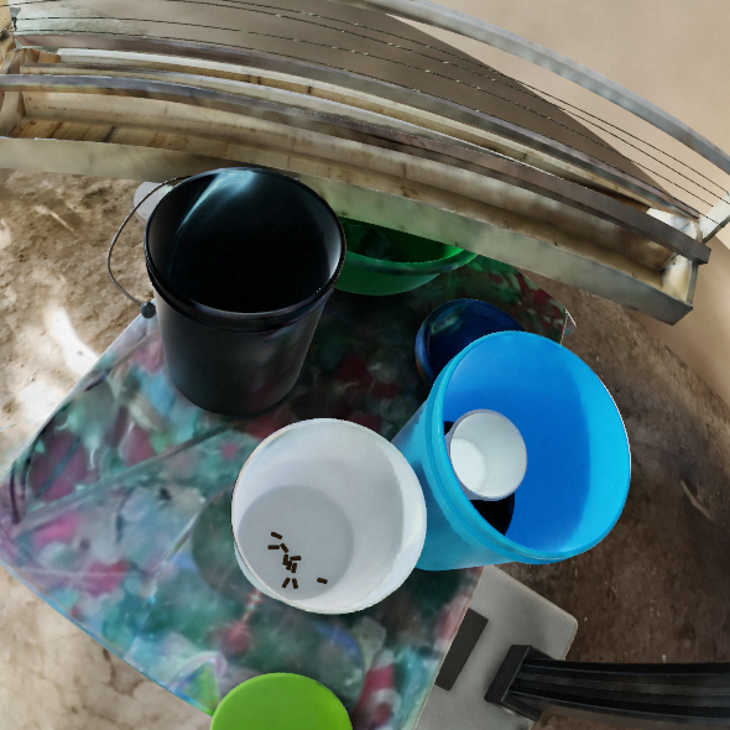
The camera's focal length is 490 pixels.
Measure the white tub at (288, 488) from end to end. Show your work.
Real size: about 13.9 cm
Edges: (328, 418), (328, 613)
Size in pixels = 613 - 418 = 195 px
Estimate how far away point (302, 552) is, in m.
0.467
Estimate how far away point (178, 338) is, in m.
0.398
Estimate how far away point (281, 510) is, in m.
0.481
